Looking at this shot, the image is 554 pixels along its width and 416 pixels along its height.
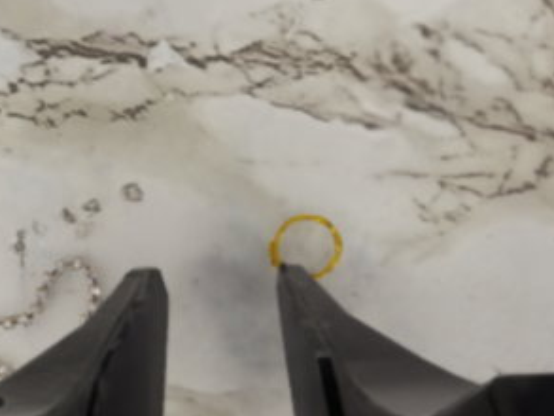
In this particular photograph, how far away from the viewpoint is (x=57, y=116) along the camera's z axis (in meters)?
0.163

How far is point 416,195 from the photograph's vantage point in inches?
6.94

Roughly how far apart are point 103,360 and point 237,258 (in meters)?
0.084

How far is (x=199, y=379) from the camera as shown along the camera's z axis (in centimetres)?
18.5

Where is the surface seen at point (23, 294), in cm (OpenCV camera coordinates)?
(-7.3, 2.5, 17.5)

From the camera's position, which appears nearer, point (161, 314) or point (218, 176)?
point (161, 314)

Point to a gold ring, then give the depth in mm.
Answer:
[275,246], 174 mm

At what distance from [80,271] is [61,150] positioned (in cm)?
3.5

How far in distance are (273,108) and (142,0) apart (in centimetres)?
4.3

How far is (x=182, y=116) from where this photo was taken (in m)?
0.166

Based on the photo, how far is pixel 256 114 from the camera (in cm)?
16.8

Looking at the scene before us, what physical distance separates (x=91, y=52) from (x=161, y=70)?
19 millimetres

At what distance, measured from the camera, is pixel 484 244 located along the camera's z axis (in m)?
0.181

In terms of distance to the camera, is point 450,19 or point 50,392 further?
point 450,19

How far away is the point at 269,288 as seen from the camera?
180 millimetres

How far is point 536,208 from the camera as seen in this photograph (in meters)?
0.180

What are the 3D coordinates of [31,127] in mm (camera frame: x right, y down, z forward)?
(-66, -22, 164)

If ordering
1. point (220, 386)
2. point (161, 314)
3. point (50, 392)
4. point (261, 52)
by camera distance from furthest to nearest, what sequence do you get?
1. point (220, 386)
2. point (261, 52)
3. point (161, 314)
4. point (50, 392)
